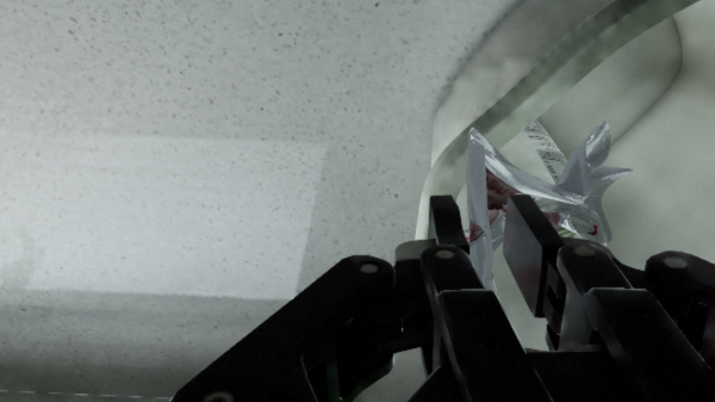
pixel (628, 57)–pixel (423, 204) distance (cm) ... 25.3
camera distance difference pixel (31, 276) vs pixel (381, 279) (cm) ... 45.6
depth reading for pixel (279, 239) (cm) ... 53.6
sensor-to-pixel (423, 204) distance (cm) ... 29.4
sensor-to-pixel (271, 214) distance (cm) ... 52.1
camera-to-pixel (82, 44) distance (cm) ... 44.2
